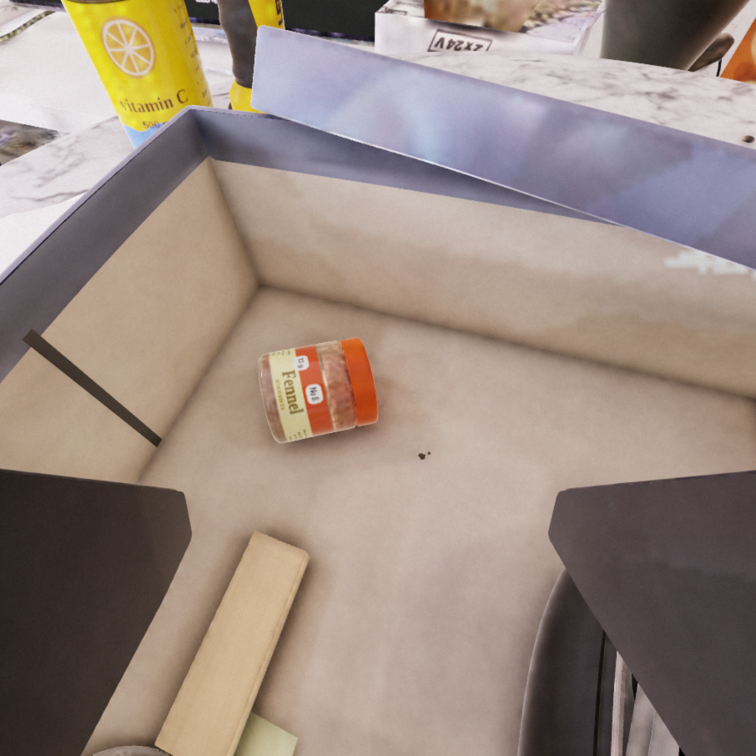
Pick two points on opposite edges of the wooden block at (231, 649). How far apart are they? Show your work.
Actual span ≈ 2.8 cm
Edges: (204, 637), (267, 667)
Span in the image = √((267 − 204)² + (667 − 637)²) = 70 px
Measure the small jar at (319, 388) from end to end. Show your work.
Actual span ≈ 4.1 cm
Edges: (262, 400), (351, 382)
Span in the image = √((351 − 262)² + (400 − 382)²) = 91 px
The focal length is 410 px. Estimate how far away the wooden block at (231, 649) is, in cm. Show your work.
Depth = focal length × actual span / span in the image = 410 × 2.8 / 70 = 16.4 cm
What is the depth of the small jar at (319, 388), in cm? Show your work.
Depth = focal length × actual span / span in the image = 410 × 4.1 / 91 = 18.5 cm
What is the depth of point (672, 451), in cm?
20.7
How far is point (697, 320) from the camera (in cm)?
19.0
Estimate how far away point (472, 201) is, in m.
0.18
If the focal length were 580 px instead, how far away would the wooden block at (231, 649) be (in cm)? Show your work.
Depth = focal length × actual span / span in the image = 580 × 2.8 / 70 = 23.2 cm
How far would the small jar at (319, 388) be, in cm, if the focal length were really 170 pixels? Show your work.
Depth = focal length × actual span / span in the image = 170 × 4.1 / 91 = 7.7 cm
